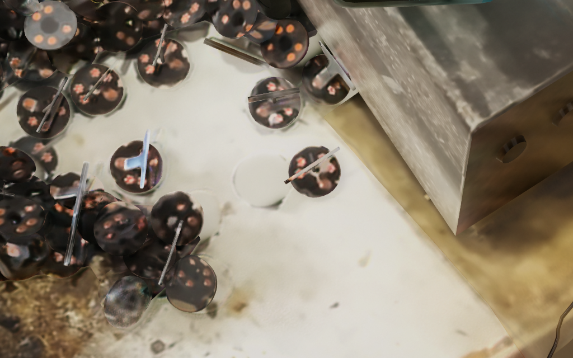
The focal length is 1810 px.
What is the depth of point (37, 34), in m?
0.854
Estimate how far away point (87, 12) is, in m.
0.864
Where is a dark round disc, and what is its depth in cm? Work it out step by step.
Position in the image: (101, 89)
Endpoints: (71, 94), (122, 84)
Size in pixels = √((122 − 71)² + (94 − 84)²) = 52 px
Real size ≈ 2.5 cm
Distance from the camera = focal length × real size ÷ size in pixels = 1810 × 2.5 ÷ 52 = 87.0 cm
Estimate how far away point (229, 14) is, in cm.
86.7
